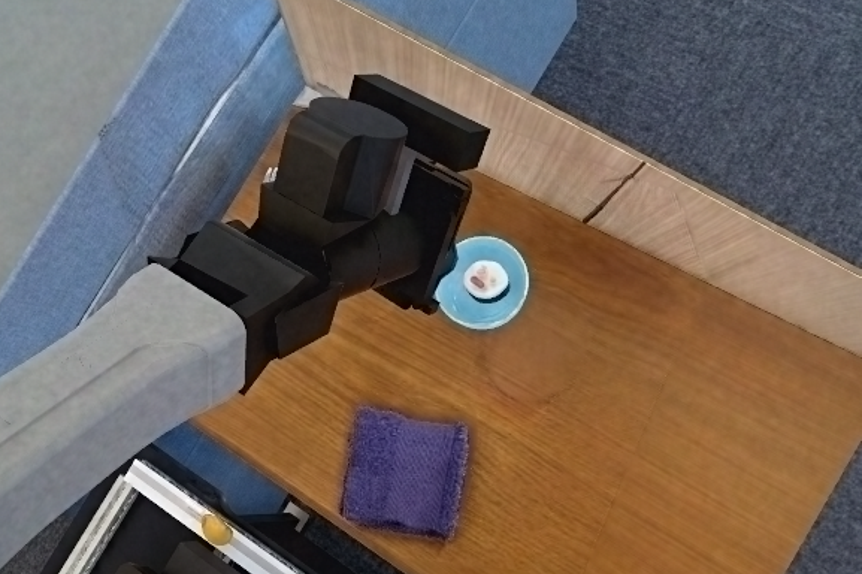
**Question:** Next, the distance between the purple folded towel at (417, 489) and the sushi at (487, 284). In centimetres, please. Return JSON.
**Answer:** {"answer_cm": 19.0}

**Question:** Verify: width of the sushi > 8 centimeters? Return JSON.
**Answer:** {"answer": false}

**Question:** need width of the purple folded towel
In centimetres, please. Return JSON.
**Answer:** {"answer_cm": 10.6}

**Question:** What is the distance between the camera and the sushi (centimetres)? Return JSON.
**Answer:** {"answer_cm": 60.4}

